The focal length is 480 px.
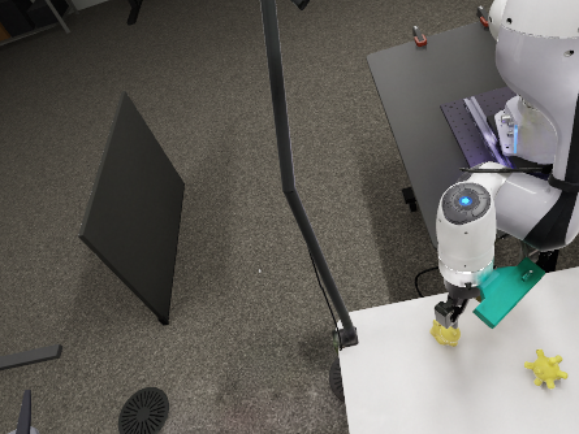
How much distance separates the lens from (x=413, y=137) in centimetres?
136.9

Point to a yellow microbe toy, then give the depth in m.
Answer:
[543, 370], 0.922 m

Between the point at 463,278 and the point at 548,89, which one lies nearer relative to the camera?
the point at 548,89

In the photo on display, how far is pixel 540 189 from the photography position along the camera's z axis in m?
0.708

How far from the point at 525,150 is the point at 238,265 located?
140.2 cm

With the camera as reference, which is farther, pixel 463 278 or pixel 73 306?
pixel 73 306

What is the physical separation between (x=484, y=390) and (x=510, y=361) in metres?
0.084

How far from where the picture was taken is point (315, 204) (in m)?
2.333

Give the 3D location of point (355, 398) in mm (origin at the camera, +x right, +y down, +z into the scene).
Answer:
(144, 394, 1040)

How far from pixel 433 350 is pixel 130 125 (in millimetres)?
1726

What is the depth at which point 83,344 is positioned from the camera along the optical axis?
2.174 m

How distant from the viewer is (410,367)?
3.448 feet

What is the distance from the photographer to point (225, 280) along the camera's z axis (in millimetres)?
2186

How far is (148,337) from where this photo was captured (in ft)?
6.887

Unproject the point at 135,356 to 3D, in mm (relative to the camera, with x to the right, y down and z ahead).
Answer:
(-657, 598, 2052)

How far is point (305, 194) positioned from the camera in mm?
2399

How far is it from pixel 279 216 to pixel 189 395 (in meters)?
0.917
